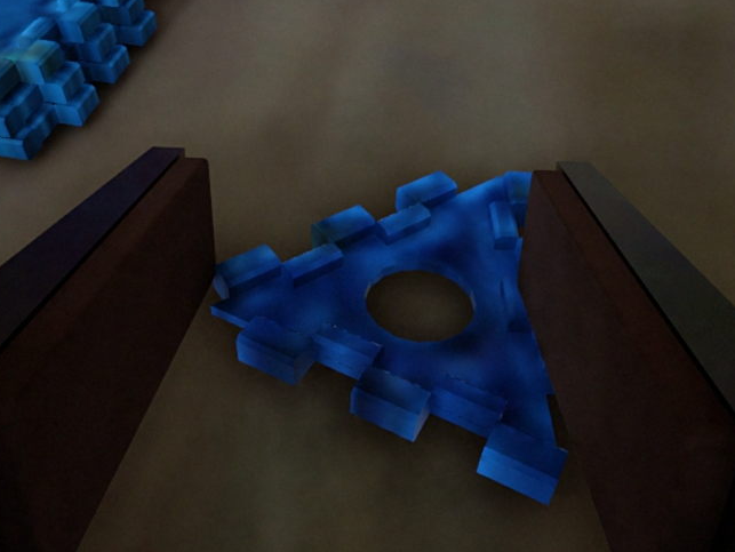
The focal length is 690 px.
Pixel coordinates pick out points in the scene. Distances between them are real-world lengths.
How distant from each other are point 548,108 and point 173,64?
8.0 cm

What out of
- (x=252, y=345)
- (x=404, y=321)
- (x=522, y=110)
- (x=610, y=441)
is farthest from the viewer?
(x=522, y=110)

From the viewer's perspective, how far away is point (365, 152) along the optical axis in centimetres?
13.0

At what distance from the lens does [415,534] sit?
0.275 feet

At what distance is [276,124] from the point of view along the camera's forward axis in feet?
0.442

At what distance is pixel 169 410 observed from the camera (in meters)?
0.094

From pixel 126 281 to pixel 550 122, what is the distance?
0.104m

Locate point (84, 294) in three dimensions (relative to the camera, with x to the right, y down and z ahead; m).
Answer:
(-0.020, 0.001, 0.049)

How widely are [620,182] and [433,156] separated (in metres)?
0.034

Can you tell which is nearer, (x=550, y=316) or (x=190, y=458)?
(x=550, y=316)

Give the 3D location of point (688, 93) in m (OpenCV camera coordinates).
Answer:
(0.068, -0.039, 0.145)

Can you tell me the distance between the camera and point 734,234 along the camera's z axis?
4.65 inches

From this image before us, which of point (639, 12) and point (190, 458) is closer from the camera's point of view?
point (190, 458)

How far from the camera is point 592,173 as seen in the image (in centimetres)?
7.5

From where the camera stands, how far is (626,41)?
0.518 ft

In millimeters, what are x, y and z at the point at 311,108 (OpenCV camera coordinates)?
(-11, -34, 138)

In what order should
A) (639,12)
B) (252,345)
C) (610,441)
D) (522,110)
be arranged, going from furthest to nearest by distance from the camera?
(639,12) > (522,110) > (252,345) > (610,441)

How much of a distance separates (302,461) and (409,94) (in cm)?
8.3

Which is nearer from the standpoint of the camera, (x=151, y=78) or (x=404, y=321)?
(x=404, y=321)

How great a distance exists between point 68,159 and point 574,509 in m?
0.103

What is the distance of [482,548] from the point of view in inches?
3.27

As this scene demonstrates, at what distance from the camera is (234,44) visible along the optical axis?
6.02 inches
